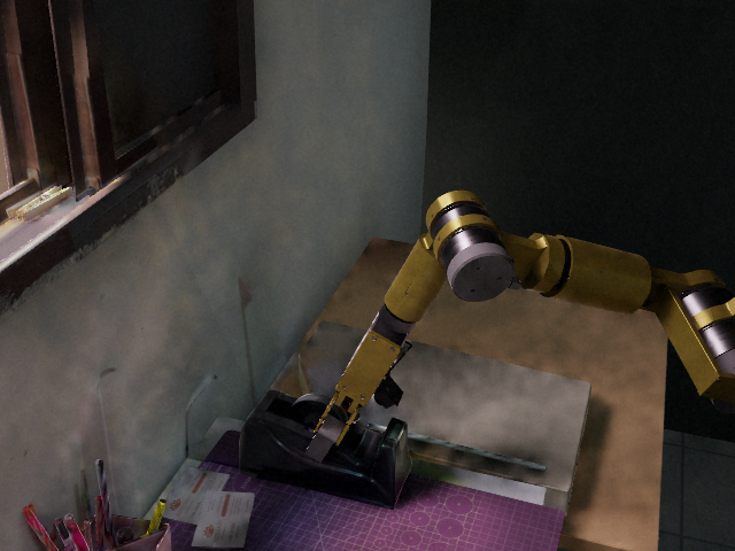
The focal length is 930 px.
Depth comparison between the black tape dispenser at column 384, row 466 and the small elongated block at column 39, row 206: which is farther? the black tape dispenser
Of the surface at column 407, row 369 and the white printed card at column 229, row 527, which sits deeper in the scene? the surface at column 407, row 369
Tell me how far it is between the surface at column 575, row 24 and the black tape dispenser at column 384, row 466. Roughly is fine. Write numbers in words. one hundred thirty centimetres
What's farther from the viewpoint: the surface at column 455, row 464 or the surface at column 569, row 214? the surface at column 569, row 214
